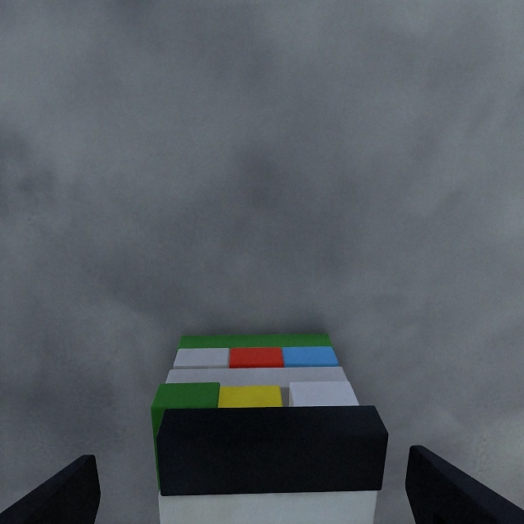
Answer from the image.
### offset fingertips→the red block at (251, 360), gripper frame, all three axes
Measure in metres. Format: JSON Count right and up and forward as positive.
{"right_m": 0.000, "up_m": 0.018, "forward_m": 0.023}

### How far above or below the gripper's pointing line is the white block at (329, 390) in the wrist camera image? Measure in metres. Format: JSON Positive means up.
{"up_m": 0.019}

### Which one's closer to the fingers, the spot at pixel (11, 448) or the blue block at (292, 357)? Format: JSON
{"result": "blue block at (292, 357)"}

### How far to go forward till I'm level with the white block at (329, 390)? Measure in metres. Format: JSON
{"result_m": 0.006}

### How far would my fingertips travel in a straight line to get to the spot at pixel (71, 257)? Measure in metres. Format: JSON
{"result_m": 0.084}

